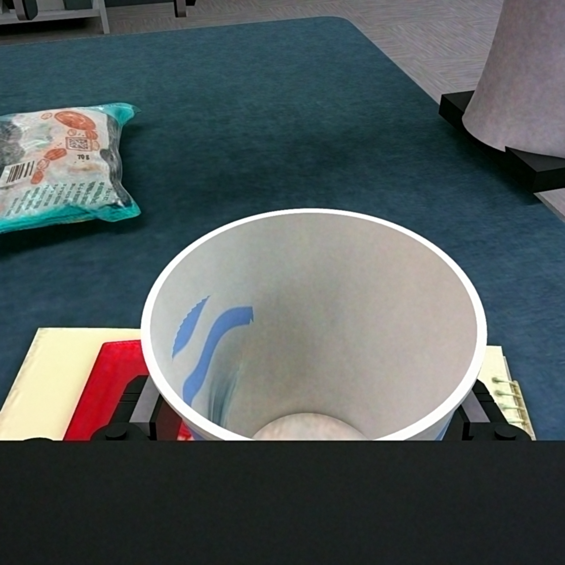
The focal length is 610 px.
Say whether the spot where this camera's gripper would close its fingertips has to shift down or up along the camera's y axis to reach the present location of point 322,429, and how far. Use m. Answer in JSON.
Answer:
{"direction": "down", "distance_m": 0.026}

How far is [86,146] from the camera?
0.530 meters

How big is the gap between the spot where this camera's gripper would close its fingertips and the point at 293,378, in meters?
0.035

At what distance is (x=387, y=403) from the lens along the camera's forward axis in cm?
21.1

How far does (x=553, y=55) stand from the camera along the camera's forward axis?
50.1 cm

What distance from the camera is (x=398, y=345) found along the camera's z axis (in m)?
0.194

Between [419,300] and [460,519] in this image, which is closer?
[460,519]

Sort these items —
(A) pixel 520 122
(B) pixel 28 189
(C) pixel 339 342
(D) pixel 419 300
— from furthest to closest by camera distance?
1. (A) pixel 520 122
2. (B) pixel 28 189
3. (C) pixel 339 342
4. (D) pixel 419 300

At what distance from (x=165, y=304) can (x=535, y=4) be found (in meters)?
0.467

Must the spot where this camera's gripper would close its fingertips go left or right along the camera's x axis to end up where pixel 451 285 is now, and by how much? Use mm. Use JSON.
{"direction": "right", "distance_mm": 38}

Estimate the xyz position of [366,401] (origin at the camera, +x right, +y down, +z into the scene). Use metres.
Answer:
(0.030, 0.043, 0.222)

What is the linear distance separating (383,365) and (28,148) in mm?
419

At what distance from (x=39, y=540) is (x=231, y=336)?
17.2cm

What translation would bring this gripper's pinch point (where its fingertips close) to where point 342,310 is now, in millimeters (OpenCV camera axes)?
(13, -22, 9)

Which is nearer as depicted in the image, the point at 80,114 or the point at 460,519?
the point at 460,519

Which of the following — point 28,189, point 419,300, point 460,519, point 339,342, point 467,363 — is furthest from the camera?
point 28,189

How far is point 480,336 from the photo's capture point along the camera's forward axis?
0.140 m

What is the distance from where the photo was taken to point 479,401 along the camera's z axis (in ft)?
0.555

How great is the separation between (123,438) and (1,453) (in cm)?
11.8

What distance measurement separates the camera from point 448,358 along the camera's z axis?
0.165 m

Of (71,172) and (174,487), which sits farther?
(71,172)

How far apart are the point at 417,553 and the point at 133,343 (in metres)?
0.368

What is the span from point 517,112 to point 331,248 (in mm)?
421

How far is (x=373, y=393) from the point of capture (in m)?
0.216

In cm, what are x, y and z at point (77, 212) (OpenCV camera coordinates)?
(-16.7, -5.7, 49.6)

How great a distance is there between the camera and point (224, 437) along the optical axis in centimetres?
12.2

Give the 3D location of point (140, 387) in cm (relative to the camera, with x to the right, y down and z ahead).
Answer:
(-4.1, 3.0, 17.6)
